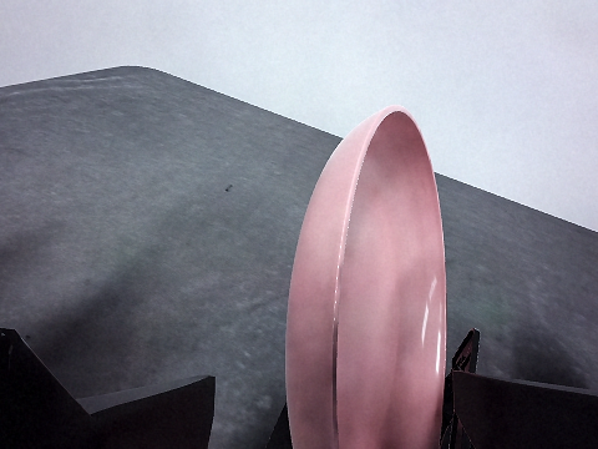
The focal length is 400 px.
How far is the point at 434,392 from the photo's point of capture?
0.254 m

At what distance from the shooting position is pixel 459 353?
0.808 feet

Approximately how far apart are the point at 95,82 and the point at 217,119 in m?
0.192

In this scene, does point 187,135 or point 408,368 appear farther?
point 187,135

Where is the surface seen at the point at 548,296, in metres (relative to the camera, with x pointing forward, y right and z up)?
(0.423, 0.257, -0.074)

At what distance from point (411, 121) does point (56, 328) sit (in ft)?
0.795

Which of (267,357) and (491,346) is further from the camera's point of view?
(491,346)

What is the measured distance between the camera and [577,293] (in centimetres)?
44.1

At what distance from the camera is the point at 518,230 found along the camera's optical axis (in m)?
0.534

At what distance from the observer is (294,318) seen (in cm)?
11.5

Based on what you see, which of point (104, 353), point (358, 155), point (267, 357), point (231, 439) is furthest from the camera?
point (267, 357)

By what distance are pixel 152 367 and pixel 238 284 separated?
3.78 inches

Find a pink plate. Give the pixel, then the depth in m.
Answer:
(349,273), 0.181 m

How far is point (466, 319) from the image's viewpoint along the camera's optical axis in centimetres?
35.7

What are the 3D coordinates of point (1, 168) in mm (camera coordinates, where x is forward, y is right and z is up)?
(358, -278, 52)

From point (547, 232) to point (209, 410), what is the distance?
0.581m

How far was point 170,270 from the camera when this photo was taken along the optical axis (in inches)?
12.25

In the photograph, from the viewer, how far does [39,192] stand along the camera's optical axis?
0.345 m
